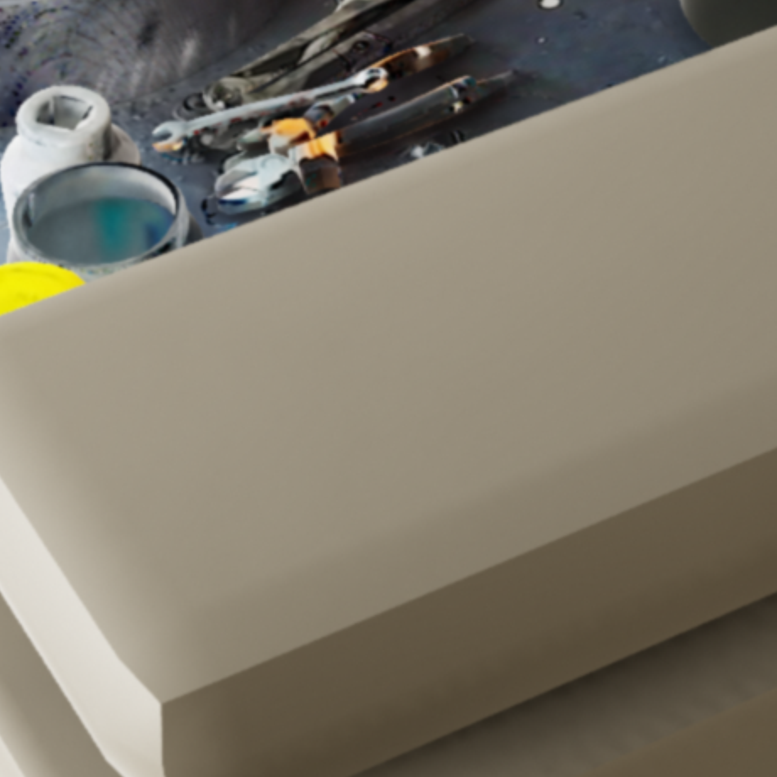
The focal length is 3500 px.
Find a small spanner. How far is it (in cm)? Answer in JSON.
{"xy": [343, 90], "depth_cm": 166.6}
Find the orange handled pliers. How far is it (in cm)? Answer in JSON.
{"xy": [423, 112], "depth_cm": 165.9}
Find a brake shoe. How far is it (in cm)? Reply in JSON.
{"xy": [173, 16], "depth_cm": 168.3}
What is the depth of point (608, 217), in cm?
85.4
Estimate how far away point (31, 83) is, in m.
1.674
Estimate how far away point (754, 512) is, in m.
0.805
